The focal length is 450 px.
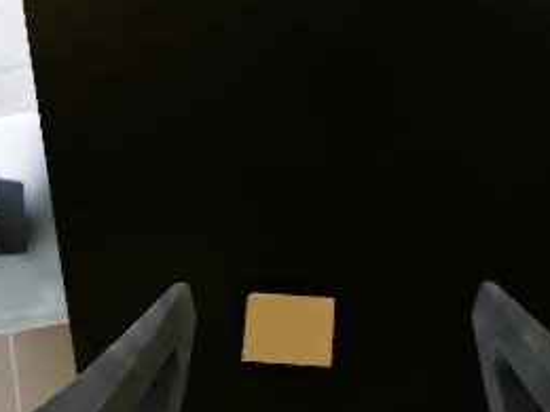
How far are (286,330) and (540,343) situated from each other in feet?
0.59

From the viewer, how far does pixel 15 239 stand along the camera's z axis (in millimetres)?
996

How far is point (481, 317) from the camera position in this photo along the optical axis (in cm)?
10.9

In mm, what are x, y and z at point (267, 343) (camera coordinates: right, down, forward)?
(0, 72, 253)

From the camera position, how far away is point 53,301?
102.2cm

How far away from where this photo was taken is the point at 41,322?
3.399 ft

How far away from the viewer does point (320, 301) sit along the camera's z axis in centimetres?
25.1

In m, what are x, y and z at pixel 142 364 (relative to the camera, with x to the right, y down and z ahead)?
(-0.024, 0.029, 0.092)

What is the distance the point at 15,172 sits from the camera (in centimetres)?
104.3

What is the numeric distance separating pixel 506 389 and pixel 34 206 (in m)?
1.09

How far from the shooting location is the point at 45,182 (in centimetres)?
103.4

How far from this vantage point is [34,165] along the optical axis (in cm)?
103.8

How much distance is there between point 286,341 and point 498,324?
16.6 centimetres
